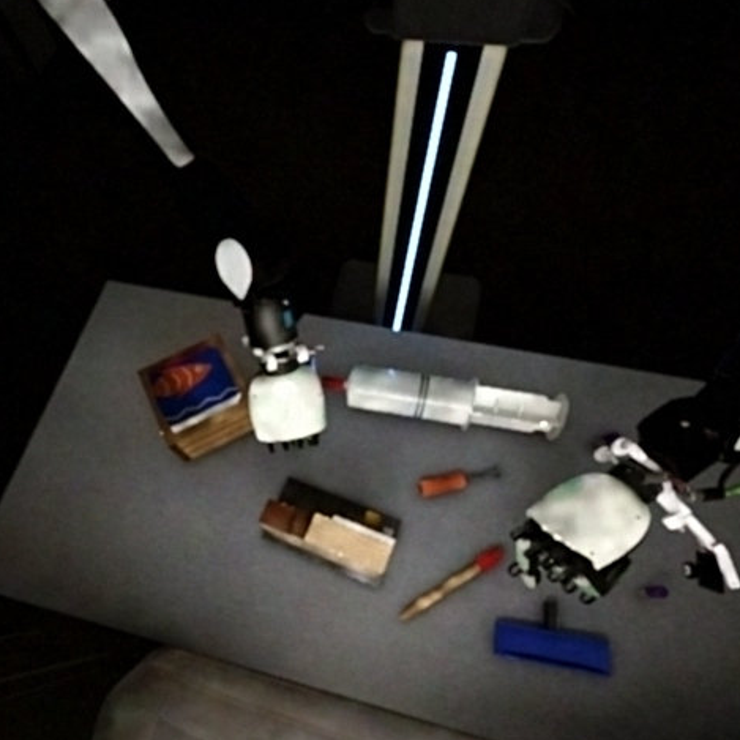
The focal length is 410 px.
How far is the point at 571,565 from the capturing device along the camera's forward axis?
0.414 metres

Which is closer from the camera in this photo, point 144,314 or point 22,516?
point 22,516

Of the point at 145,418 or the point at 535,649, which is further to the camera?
the point at 145,418

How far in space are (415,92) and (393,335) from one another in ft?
1.143

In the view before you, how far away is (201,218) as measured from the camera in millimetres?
434

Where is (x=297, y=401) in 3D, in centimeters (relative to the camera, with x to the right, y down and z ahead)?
(-9.1, 4.2, 49.1)

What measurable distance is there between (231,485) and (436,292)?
1094 millimetres

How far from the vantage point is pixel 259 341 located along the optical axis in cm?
45.4

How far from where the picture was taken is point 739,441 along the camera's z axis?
0.449 m

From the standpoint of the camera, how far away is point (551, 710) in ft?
1.685

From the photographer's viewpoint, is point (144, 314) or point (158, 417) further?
point (144, 314)

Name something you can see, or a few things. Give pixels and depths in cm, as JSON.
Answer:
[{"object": "upright wooden block", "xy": [311, 521], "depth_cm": 46.8}, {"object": "wooden box", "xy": [175, 385], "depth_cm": 63.1}, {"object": "syringe", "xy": [475, 398], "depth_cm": 69.3}, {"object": "crate", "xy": [201, 437], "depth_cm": 61.9}]

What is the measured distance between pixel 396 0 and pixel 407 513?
25.70 inches

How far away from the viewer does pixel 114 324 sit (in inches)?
30.95

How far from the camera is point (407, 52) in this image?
69.0 cm

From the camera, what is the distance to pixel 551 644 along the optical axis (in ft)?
1.811

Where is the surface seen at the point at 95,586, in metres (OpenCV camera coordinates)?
(-0.434, 0.338, 0.538)

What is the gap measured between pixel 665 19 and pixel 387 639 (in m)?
0.804
